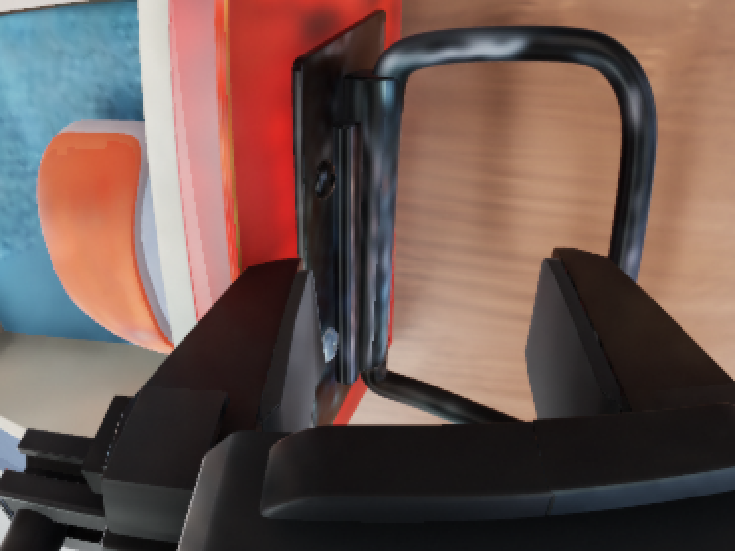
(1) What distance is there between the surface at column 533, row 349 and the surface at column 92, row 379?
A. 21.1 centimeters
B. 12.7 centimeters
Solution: B. 12.7 centimeters
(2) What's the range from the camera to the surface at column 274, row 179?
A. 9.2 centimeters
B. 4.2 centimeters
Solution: A. 9.2 centimeters
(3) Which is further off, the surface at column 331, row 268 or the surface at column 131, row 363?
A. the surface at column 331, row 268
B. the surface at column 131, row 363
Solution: B. the surface at column 131, row 363
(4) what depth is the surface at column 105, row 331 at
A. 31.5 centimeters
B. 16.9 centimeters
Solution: B. 16.9 centimeters
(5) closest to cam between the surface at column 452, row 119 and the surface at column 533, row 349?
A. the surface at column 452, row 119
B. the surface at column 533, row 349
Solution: B. the surface at column 533, row 349
